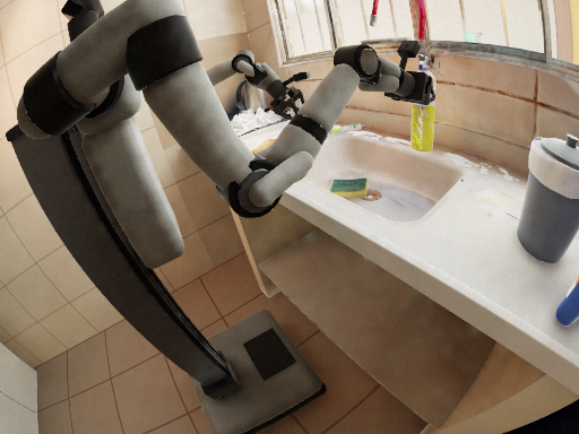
Camera-wise, the grey lidded container at (559, 222) or the spot at (197, 192), which is closer? Tell me briefly. -> The grey lidded container at (559, 222) sits closer.
is the yellow dish soap bottle at (418, 111) further away than 300mm from cam
Return a boolean. -> True
How far is the spot at (264, 220) from me, looking through this camera? Tell me briefly. -> Looks like 1153mm.
distance camera the spot at (216, 20)
Tell me briefly. -> It's about 1027mm away.
